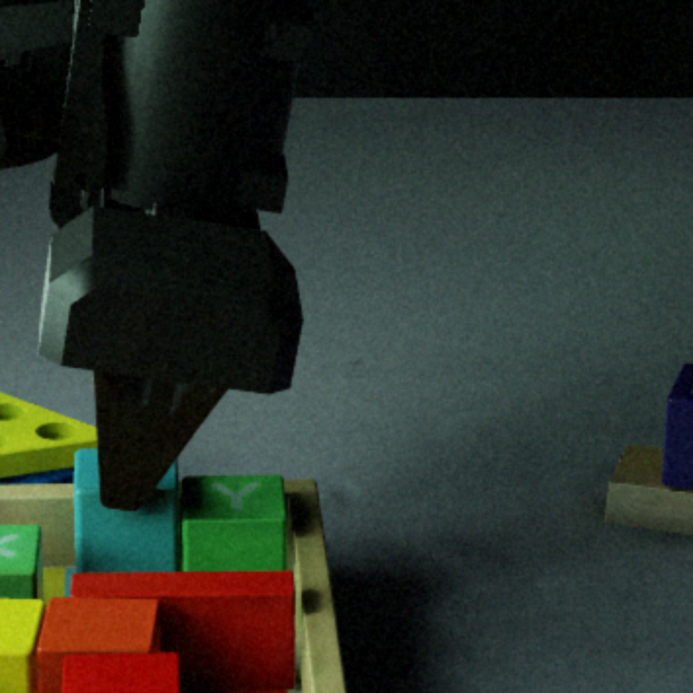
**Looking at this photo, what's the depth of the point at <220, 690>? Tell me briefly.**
Close to 749 millimetres.

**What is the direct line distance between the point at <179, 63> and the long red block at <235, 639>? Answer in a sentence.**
I get 153 millimetres.

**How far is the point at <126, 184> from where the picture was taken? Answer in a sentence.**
I'd estimate 726 millimetres.

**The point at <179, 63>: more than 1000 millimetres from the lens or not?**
No

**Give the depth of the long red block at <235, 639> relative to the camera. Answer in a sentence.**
It's 743 millimetres away.

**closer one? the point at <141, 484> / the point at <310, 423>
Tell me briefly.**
Should be the point at <141, 484>.

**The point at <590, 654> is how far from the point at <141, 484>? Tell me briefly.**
Approximately 134 millimetres.

